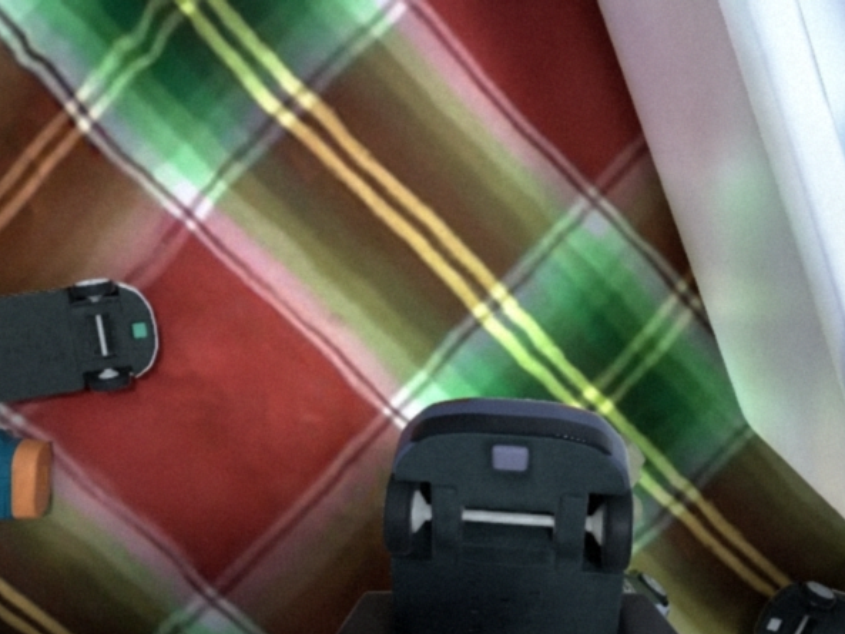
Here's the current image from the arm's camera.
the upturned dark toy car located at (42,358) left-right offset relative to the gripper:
10.8 cm left
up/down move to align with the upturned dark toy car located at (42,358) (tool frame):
3.1 cm down
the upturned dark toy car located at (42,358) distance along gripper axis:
11.9 cm
